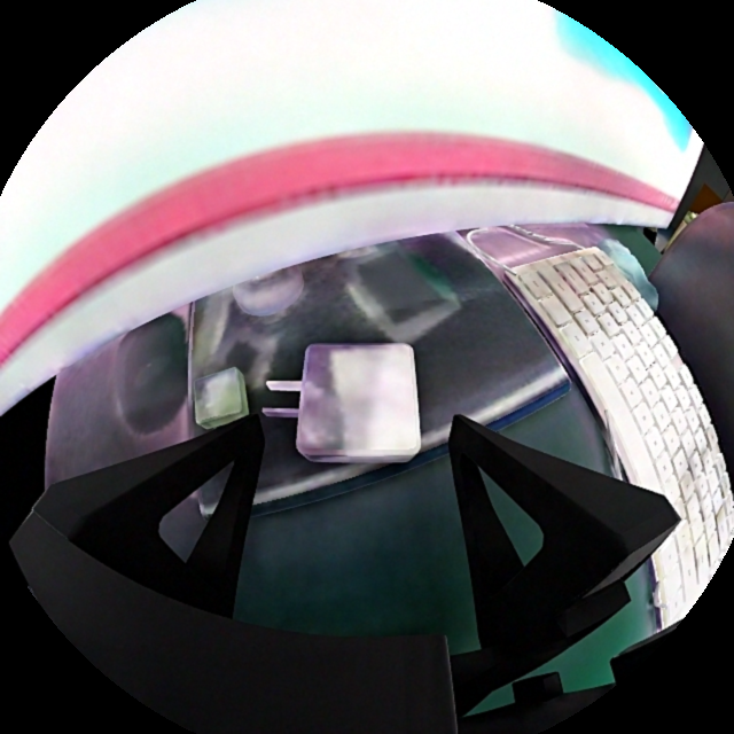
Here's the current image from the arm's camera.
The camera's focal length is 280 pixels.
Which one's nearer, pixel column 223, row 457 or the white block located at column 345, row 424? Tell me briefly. Pretty sure it's pixel column 223, row 457.
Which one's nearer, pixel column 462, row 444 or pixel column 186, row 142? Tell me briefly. Pretty sure it's pixel column 186, row 142.
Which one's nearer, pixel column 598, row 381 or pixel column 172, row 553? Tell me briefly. Pretty sure it's pixel column 172, row 553.
